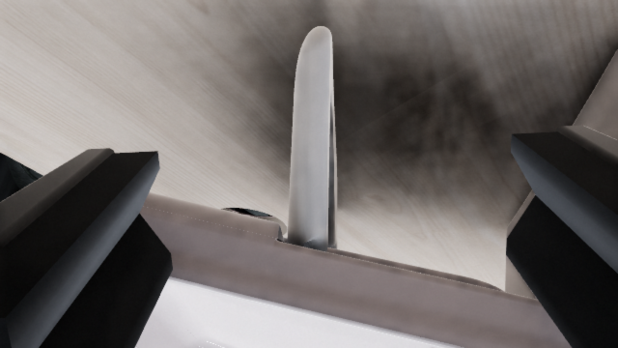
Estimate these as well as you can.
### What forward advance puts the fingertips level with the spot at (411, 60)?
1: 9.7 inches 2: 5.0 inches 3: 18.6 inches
2

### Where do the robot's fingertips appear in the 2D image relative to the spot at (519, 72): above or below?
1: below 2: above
1

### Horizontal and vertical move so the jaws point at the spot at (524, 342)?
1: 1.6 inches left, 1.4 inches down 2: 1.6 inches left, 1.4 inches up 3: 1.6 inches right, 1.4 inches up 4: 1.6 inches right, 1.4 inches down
4

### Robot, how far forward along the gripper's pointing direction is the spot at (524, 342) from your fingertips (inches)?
0.4 inches

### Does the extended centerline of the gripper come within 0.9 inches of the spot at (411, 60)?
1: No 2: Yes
1

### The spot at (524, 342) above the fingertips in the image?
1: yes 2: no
2

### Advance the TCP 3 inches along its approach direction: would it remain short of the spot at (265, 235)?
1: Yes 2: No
2

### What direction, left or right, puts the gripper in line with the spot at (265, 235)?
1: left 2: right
1

